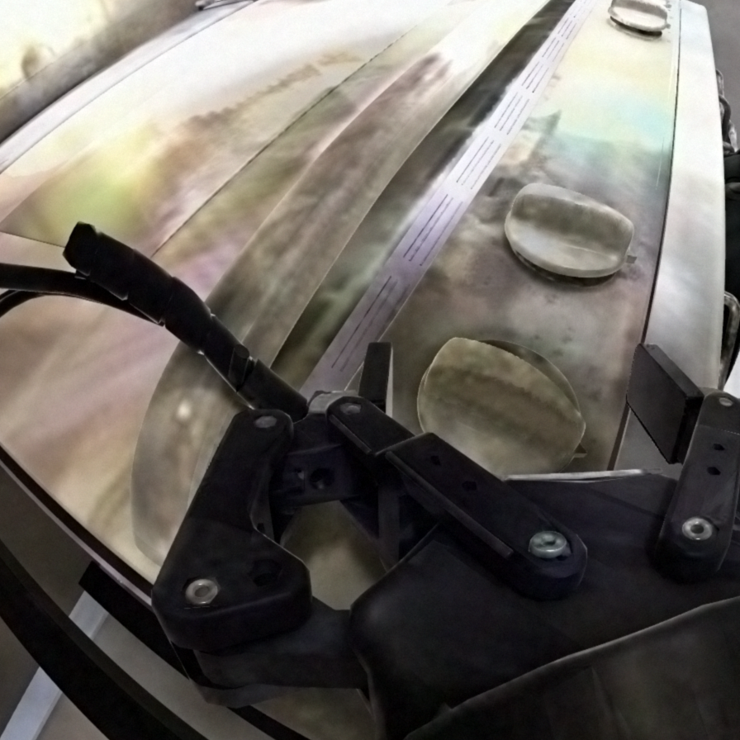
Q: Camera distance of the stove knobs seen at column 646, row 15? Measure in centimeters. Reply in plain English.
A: The camera sees the stove knobs seen at column 646, row 15 at a depth of 35.0 cm.
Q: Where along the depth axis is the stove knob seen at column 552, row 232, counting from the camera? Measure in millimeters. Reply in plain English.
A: The camera sees the stove knob seen at column 552, row 232 at a depth of 201 mm.
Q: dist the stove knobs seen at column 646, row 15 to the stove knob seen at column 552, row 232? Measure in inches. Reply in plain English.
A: As the crow flies, the stove knobs seen at column 646, row 15 to the stove knob seen at column 552, row 232 is 13.5 in.
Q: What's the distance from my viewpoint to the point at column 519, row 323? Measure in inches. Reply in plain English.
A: From the viewpoint of this photo, the point at column 519, row 323 is 7.6 in away.
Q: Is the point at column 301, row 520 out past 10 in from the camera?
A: No
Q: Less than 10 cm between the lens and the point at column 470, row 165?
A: No
